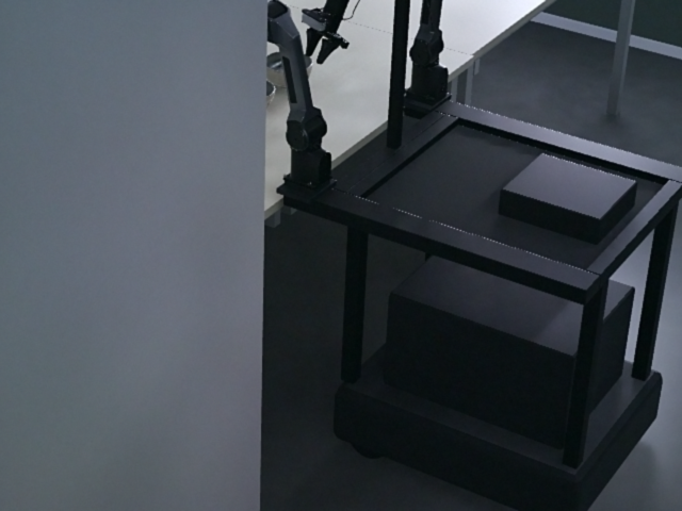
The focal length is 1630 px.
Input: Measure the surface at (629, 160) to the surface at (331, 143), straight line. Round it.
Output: 0.8 meters
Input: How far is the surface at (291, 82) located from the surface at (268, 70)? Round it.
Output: 0.6 meters
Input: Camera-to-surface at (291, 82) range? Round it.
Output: 3.8 meters
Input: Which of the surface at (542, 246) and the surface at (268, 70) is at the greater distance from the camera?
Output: the surface at (268, 70)
